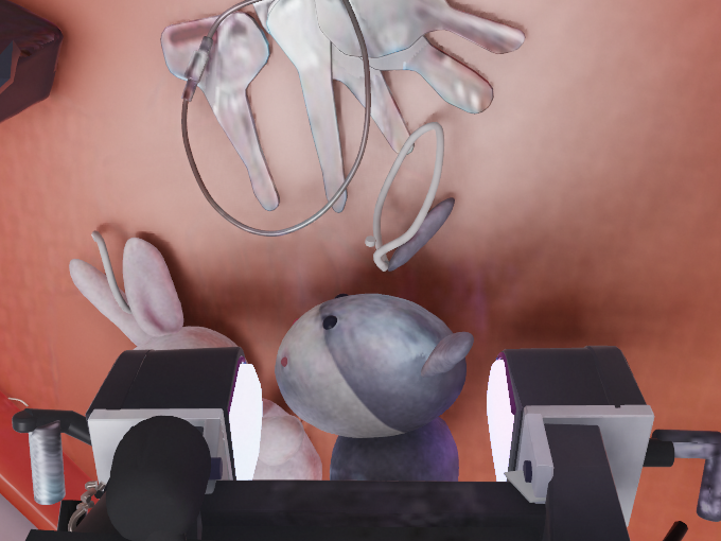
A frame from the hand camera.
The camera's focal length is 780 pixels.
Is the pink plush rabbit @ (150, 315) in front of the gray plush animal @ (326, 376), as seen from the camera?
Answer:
no
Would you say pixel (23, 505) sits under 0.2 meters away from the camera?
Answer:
no
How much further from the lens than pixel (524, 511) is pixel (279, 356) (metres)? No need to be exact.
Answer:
0.04
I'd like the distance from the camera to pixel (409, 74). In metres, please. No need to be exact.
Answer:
0.19
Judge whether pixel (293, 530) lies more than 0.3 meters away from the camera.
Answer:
no
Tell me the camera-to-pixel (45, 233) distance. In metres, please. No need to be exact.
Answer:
0.22
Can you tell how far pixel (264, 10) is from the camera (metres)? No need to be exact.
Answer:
0.19
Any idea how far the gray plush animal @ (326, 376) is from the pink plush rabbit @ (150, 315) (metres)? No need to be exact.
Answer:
0.07
